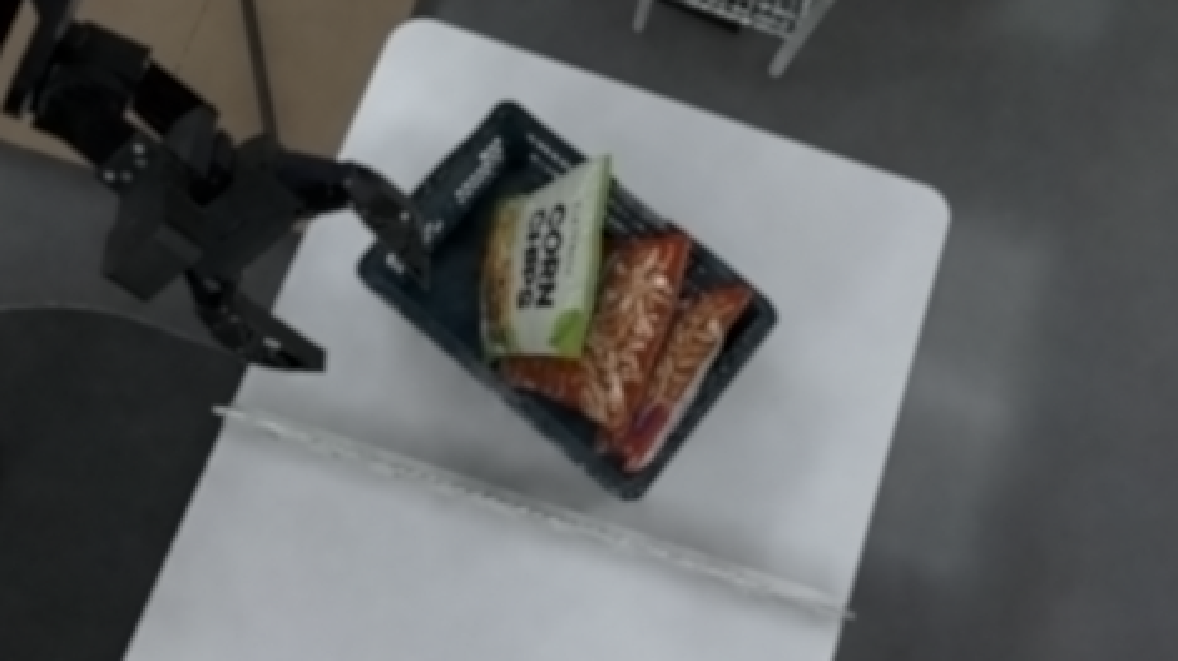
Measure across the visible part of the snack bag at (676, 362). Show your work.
Actual size: about 15.6 cm
Edges: (621, 455), (720, 290)
Apparent size = sqrt((720 - 621)^2 + (455 - 290)^2) = 192 px
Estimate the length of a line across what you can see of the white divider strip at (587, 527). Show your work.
Actual size: about 59.7 cm
Edges: (217, 408), (854, 614)
Apparent size = sqrt((854 - 217)^2 + (614 - 408)^2) = 669 px
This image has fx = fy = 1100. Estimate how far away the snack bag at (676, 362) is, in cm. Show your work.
Distance from the camera = focal length * actual size / apparent size = 1100 * 15.6 / 192 = 89.4 cm
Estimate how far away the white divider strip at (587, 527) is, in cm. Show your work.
Distance from the camera = focal length * actual size / apparent size = 1100 * 59.7 / 669 = 98.2 cm
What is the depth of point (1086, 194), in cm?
189.9
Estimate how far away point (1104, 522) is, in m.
1.764
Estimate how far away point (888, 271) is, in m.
1.091
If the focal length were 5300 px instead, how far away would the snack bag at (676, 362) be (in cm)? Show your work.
Distance from the camera = focal length * actual size / apparent size = 5300 * 15.6 / 192 = 430.6 cm
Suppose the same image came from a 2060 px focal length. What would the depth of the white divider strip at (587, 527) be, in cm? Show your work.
Distance from the camera = focal length * actual size / apparent size = 2060 * 59.7 / 669 = 183.8 cm
